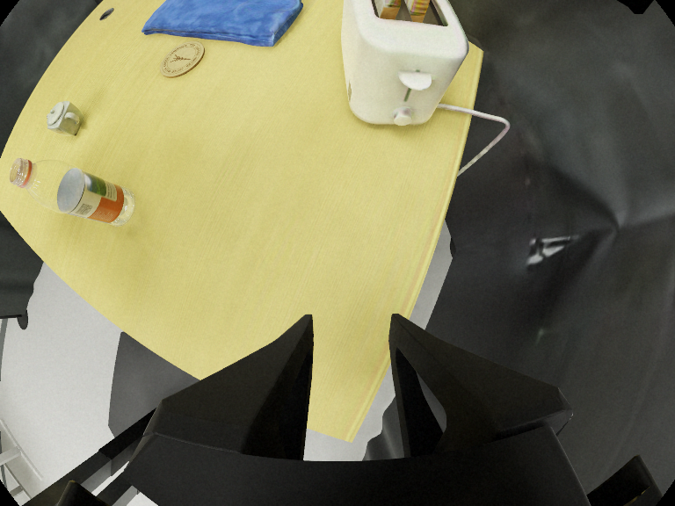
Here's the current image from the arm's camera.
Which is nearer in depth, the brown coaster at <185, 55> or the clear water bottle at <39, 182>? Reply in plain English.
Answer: The nearer to the camera, of the brown coaster at <185, 55> and the clear water bottle at <39, 182>, is the clear water bottle.
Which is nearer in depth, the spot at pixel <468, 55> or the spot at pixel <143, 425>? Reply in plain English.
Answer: The nearer to the camera, of the spot at pixel <468, 55> and the spot at pixel <143, 425>, is the spot at pixel <468, 55>.
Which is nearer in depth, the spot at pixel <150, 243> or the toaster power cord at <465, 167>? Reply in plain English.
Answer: The nearer to the camera, of the spot at pixel <150, 243> and the toaster power cord at <465, 167>, is the spot at pixel <150, 243>.
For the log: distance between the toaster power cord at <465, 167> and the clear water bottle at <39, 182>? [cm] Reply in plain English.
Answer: Between the toaster power cord at <465, 167> and the clear water bottle at <39, 182>, the distance is 77.6 cm.
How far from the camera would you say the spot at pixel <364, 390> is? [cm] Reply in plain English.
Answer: Judging by eye, the spot at pixel <364, 390> is 34.9 cm from the camera.
